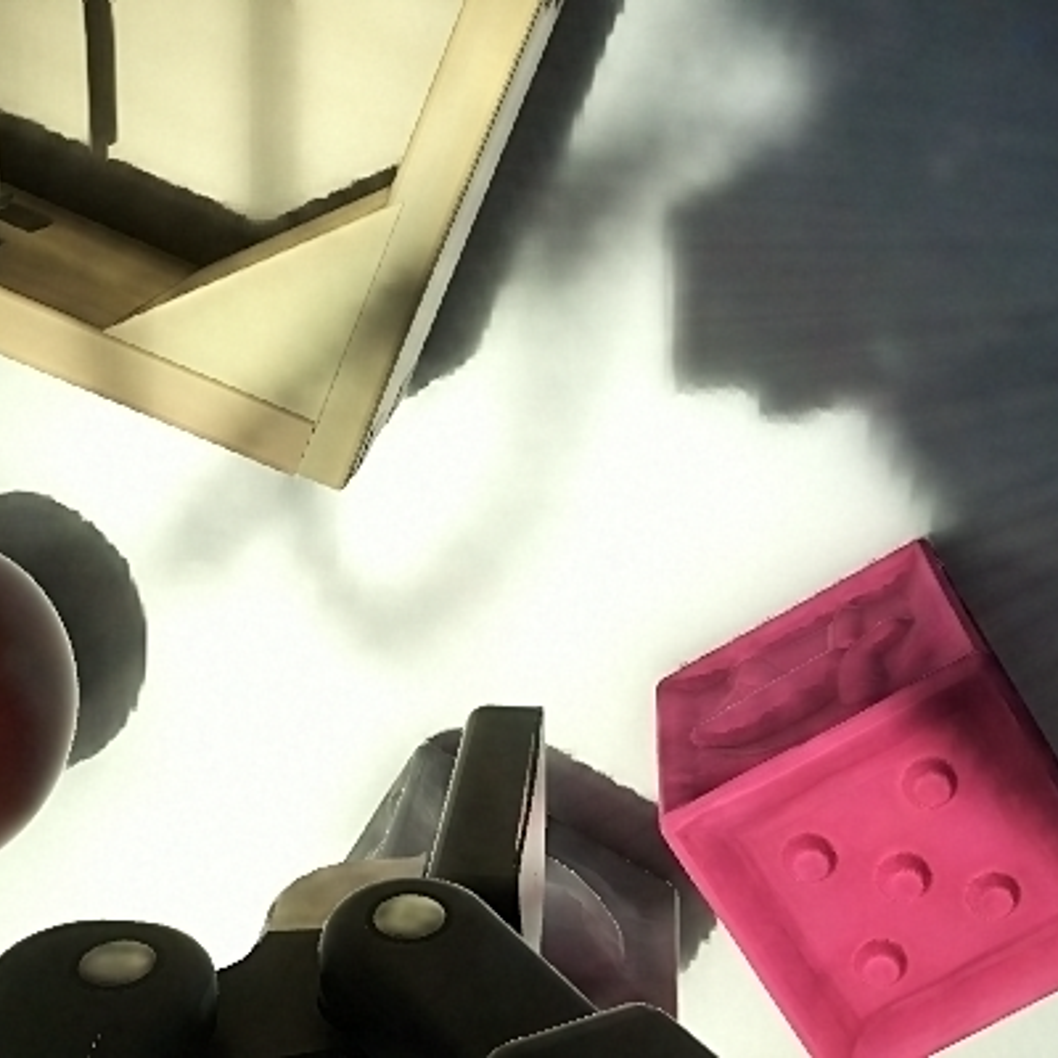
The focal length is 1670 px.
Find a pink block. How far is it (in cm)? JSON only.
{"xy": [868, 813], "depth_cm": 24.2}
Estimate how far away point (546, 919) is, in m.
0.264
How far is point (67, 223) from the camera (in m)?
0.255
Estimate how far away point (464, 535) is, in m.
0.282
